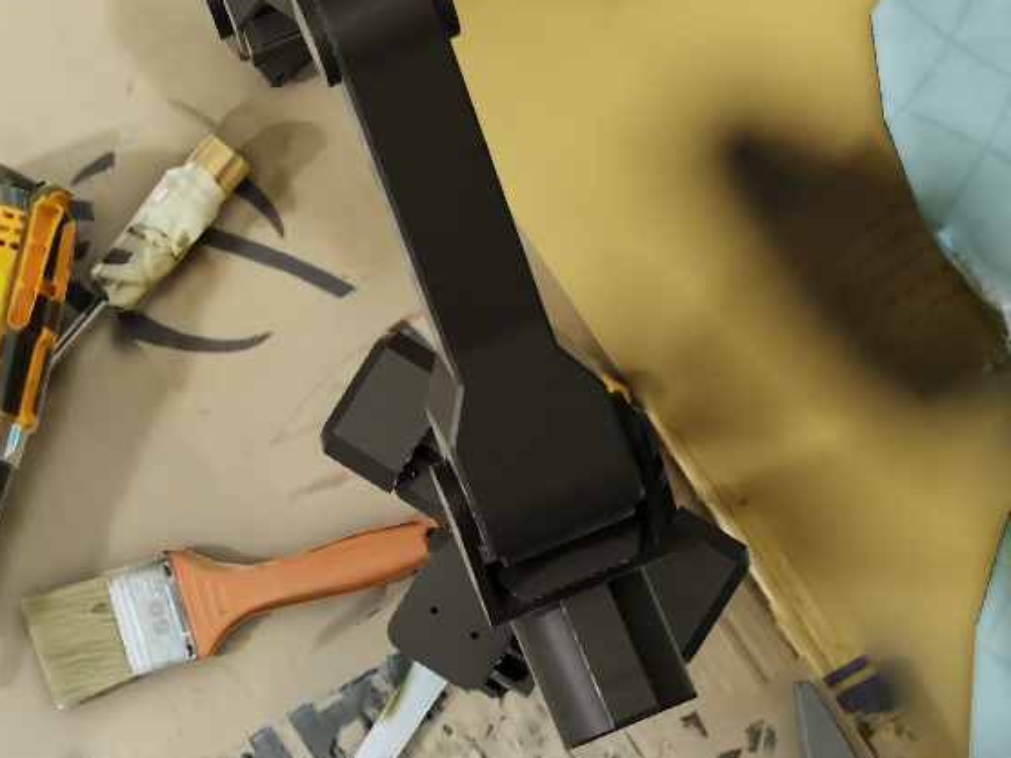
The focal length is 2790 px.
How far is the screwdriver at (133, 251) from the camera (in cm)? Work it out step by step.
Actual span ≈ 2.9 cm
Opposite edges: (116, 238), (165, 276)
Span in the image = √((165 − 116)² + (276 − 238)²) = 62 px
Distance = focal length × actual span / span in the image = 2790 × 2.9 / 62 = 130.5 cm
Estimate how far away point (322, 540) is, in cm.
132.2
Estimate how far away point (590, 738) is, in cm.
108.8
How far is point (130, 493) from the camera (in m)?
1.325
